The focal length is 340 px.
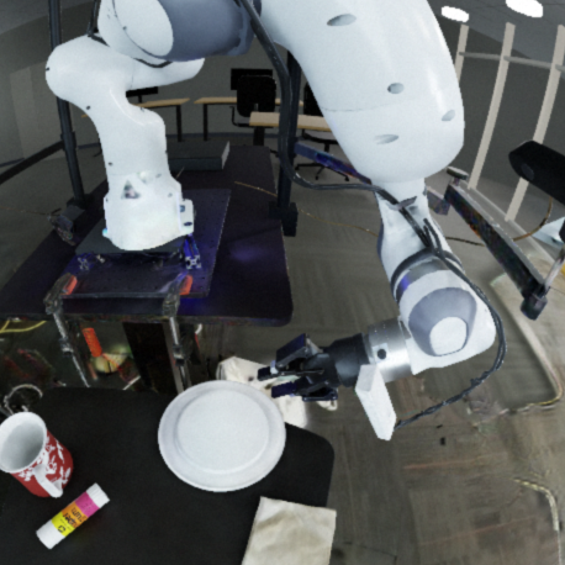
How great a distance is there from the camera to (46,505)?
0.31 meters

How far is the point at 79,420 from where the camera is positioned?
1.432 ft

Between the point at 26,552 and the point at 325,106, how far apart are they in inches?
23.87

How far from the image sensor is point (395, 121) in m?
0.20

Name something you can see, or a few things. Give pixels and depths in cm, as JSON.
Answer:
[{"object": "white plate", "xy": [200, 431], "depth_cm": 44.0}, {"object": "glue stick", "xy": [90, 501], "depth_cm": 31.3}, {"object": "dark rectangular box", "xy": [205, 156], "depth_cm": 109.0}]

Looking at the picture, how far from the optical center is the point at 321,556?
12.32 inches

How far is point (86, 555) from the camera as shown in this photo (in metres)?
0.27

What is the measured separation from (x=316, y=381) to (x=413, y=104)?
410 millimetres

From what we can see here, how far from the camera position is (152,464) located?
1.306ft

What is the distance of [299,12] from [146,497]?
53.0cm

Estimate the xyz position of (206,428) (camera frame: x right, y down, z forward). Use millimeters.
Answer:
(-110, 210, 445)

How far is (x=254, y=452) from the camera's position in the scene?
0.42 meters

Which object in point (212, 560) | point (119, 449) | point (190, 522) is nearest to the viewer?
point (212, 560)

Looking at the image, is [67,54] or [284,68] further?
[67,54]

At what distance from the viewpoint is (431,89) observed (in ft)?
0.59

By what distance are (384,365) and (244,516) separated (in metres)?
0.27

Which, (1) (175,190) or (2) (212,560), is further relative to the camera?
(1) (175,190)

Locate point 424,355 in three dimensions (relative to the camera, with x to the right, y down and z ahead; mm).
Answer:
(191, 91, 413)
